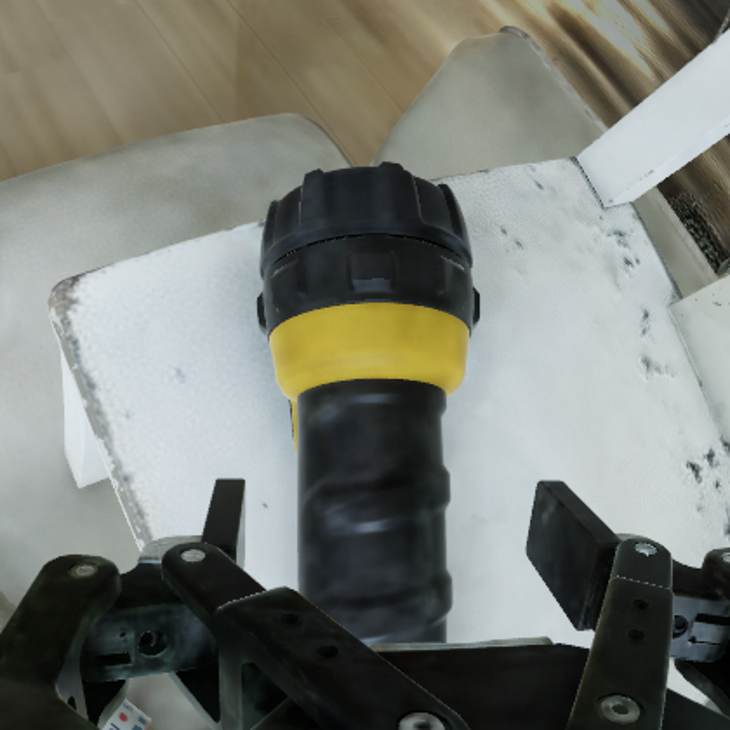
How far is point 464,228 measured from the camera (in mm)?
199

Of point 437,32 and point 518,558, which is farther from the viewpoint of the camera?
point 437,32

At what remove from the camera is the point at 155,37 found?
45.53 inches

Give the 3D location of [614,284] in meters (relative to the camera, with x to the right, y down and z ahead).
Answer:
(0.121, -0.040, 0.310)

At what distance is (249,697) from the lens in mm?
90

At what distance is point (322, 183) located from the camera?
18.7 centimetres

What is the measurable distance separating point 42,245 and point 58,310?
0.29 m

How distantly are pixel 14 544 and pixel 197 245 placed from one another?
12.61 inches

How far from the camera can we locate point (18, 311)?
0.42m

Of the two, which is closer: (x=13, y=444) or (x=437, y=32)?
(x=13, y=444)

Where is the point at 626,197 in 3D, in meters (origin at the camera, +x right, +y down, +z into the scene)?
(0.137, -0.087, 0.325)

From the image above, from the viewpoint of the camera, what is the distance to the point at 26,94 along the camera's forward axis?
1.00 meters

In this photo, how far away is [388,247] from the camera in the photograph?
0.582ft

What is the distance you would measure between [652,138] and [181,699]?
0.45 metres

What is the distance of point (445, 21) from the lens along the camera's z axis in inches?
60.50

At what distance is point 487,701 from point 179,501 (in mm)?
137

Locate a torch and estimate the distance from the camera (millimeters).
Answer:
[390, 273], 174 millimeters

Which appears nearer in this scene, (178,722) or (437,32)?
(178,722)
